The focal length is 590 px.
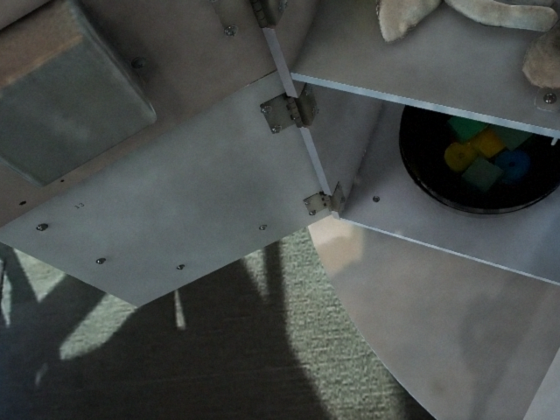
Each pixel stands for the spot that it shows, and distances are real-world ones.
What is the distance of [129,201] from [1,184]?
12.0 cm

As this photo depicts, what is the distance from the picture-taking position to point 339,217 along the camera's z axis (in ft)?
2.196

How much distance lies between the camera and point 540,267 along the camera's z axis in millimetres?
605

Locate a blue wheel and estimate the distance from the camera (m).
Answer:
(518, 174), 0.609 m

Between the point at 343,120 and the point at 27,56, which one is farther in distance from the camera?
the point at 343,120

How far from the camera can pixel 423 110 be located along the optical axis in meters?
0.648

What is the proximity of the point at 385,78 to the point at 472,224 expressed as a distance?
0.300 meters

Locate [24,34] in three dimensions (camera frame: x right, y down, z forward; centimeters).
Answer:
(-12.3, -8.5, 28.4)

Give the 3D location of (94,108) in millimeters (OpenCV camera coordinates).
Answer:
(-99, -54, 315)

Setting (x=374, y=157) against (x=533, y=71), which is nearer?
(x=533, y=71)

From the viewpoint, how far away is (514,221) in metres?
0.627

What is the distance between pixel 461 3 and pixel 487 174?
0.856 ft

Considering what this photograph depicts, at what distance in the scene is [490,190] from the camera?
2.000ft

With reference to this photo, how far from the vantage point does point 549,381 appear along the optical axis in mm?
444

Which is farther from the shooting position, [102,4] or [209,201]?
[209,201]

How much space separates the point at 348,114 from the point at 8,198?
321 mm

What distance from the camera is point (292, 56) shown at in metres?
0.401

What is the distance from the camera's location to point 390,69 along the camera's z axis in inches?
15.32
